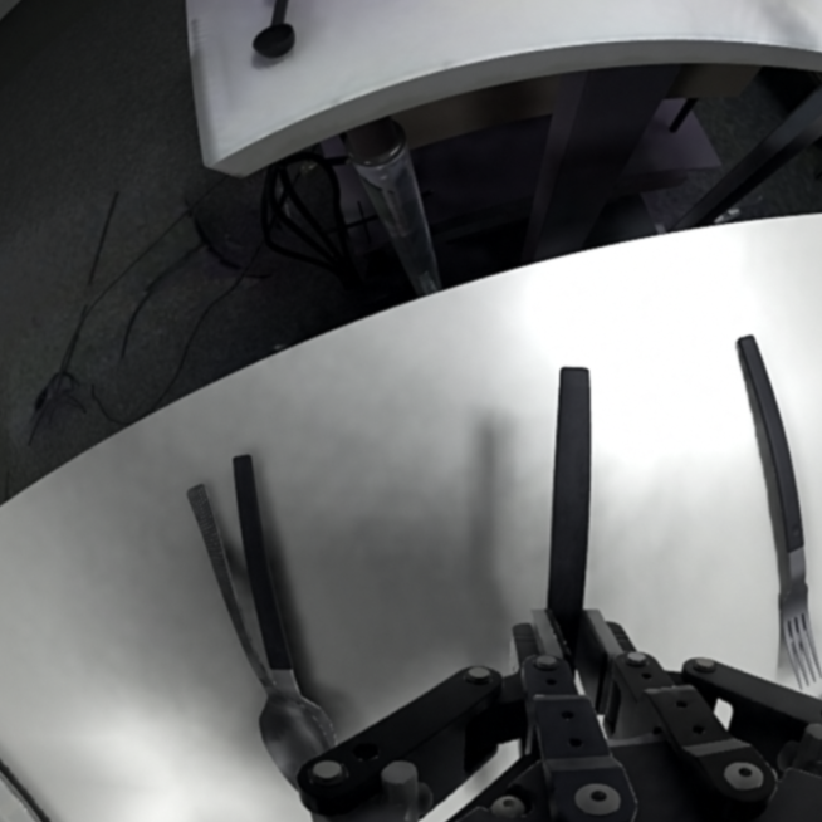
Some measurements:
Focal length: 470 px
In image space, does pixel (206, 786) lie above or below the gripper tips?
Below
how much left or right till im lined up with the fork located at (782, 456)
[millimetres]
Right: 120 mm
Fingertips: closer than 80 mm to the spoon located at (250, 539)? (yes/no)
No
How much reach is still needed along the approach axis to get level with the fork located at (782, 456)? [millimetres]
Approx. 45 mm
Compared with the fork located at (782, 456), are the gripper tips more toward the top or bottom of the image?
Bottom
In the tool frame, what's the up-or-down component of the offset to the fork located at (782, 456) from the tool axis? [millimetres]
Up: 62 mm
